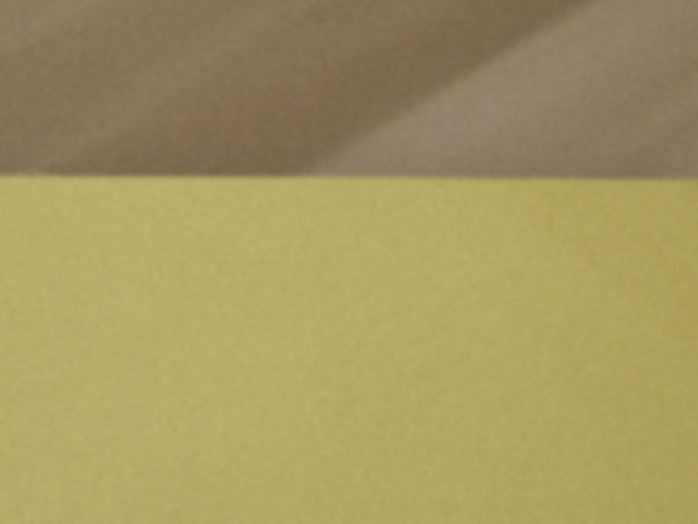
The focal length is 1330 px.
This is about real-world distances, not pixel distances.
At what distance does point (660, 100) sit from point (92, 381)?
8.3 cm

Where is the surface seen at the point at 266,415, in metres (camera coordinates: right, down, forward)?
(-0.009, 0.016, 0.138)

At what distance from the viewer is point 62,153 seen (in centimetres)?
16.2

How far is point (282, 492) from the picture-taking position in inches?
5.20

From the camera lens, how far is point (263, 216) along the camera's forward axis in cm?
15.6

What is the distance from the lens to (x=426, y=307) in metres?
0.149

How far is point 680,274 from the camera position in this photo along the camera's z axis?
0.508ft

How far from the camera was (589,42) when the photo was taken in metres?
0.181

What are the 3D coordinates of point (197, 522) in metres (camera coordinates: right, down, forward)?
(-0.015, 0.025, 0.129)

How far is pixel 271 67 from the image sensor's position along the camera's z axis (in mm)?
174

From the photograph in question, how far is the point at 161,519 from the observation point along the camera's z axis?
12.9 cm

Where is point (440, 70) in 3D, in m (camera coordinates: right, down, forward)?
(0.012, -0.025, 0.176)

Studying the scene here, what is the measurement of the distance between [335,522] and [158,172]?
0.173 feet

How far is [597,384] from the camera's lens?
144 millimetres
